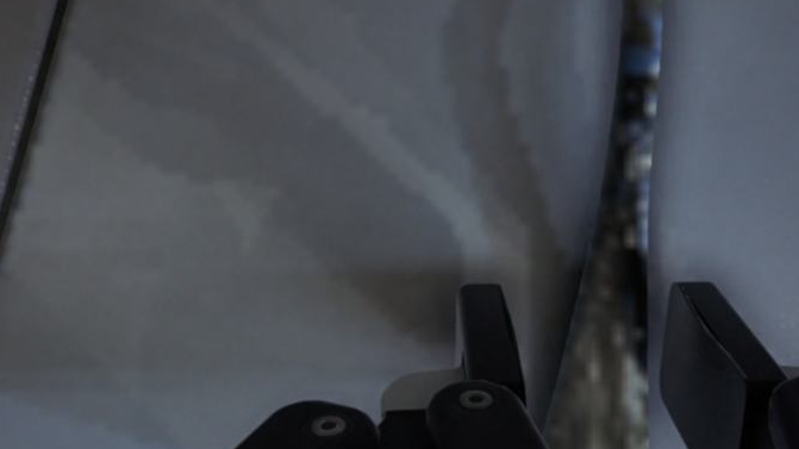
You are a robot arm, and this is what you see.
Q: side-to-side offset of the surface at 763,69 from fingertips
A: right by 2.7 cm
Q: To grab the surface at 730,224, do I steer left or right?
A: right
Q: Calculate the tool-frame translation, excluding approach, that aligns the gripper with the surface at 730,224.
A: right by 2.5 cm, up by 1.8 cm
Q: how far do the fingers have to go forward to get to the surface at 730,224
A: 0.5 cm
